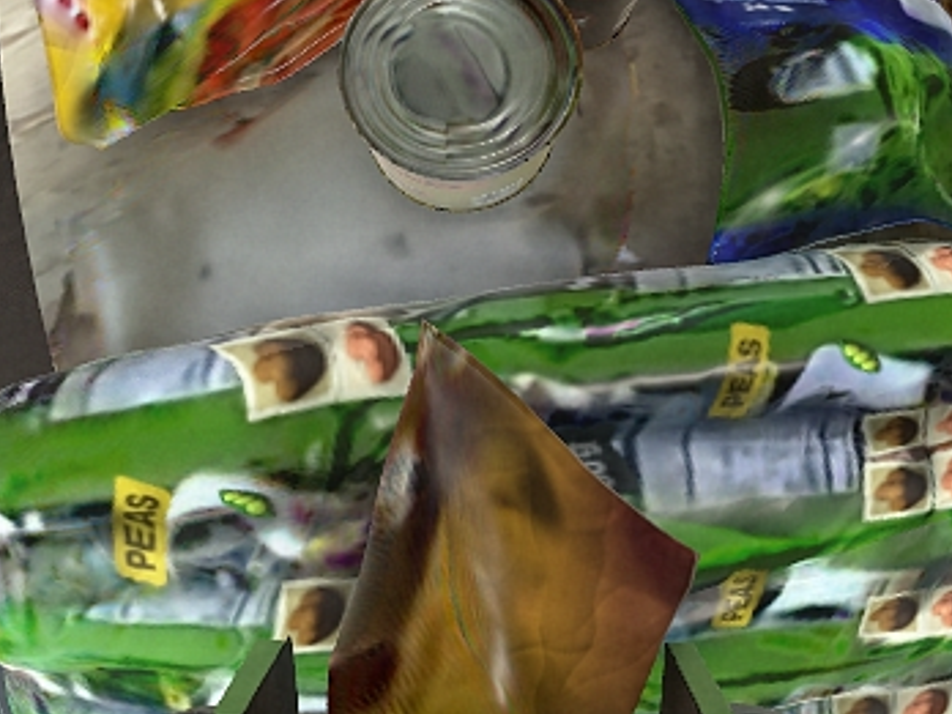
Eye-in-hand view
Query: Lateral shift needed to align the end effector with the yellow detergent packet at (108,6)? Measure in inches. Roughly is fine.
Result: Left by 5in.
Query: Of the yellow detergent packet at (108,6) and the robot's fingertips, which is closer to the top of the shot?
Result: The yellow detergent packet at (108,6).
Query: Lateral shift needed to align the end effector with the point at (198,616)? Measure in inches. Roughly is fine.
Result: Left by 3in.
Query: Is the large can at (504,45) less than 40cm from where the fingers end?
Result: Yes.
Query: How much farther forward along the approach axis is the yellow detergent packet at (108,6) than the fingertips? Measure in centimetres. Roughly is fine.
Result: 5cm.
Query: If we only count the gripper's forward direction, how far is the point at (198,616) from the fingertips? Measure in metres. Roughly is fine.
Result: 0.02m.
